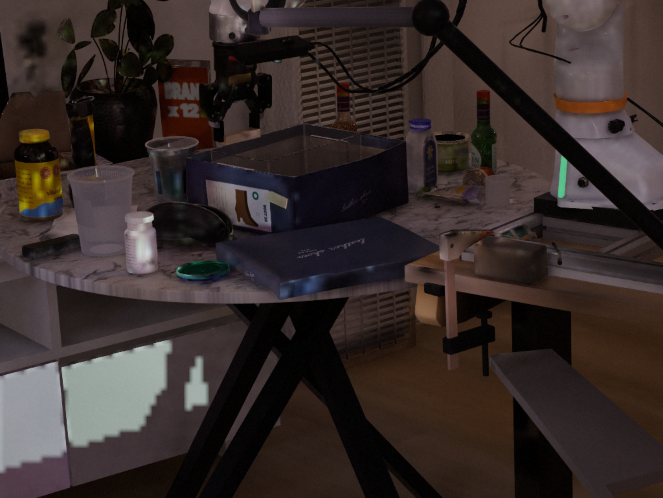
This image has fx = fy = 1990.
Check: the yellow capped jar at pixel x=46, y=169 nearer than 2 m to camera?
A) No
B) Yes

A) No

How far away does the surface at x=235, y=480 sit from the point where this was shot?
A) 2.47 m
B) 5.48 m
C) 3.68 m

C) 3.68 m

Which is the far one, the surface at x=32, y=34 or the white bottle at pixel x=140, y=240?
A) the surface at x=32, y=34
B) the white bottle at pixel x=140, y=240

A) the surface at x=32, y=34

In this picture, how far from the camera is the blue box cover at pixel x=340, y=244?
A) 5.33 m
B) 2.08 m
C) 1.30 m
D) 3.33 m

D) 3.33 m

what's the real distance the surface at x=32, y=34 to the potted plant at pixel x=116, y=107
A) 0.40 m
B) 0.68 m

A) 0.40 m

